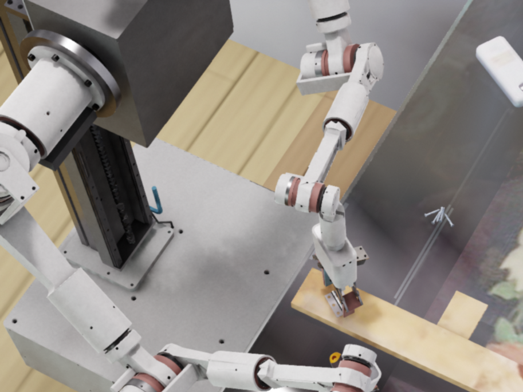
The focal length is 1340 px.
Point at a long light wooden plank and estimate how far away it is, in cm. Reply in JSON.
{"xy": [422, 348], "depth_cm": 228.9}
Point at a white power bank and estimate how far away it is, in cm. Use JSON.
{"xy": [511, 63], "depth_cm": 256.6}
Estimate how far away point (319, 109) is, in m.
3.575
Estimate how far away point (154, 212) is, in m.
2.903
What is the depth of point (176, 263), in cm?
289.6
